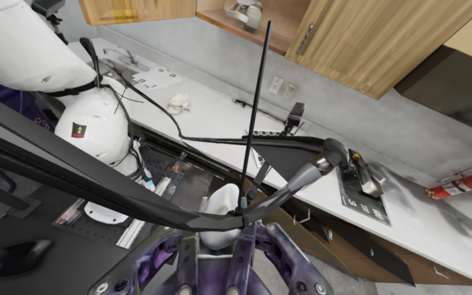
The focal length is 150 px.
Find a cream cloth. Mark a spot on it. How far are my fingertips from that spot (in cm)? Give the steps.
Where the fingertips would meet: at (224, 203), depth ≈ 18.0 cm
Cream cloth: at (180, 101), depth ≈ 96.8 cm
Forward = object depth - fingertip depth = 96.8 - 18.0 = 78.8 cm
Right of the fingertips ≈ -34.3 cm
Down from the fingertips ≈ -36.4 cm
Distance = √(forward² + right² + down²) = √(78.8² + (-34.3)² + (-36.4)²) = 93.3 cm
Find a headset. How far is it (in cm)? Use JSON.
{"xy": [249, 15], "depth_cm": 65.7}
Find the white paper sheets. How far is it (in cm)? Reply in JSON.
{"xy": [153, 81], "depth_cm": 110.2}
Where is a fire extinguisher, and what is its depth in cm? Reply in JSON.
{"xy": [448, 188], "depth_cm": 108.7}
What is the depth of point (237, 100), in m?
1.221
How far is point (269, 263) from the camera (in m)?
1.345
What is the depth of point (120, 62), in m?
1.142
